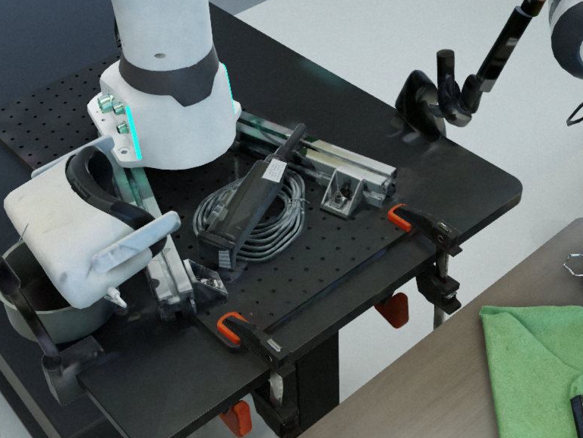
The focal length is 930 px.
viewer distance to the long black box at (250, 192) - 1.11 meters
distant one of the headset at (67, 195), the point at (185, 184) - the point at (185, 184)
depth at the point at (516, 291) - 1.09 meters
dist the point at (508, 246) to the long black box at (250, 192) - 1.22 meters
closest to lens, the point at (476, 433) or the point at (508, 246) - the point at (476, 433)
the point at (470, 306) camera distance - 1.08 meters
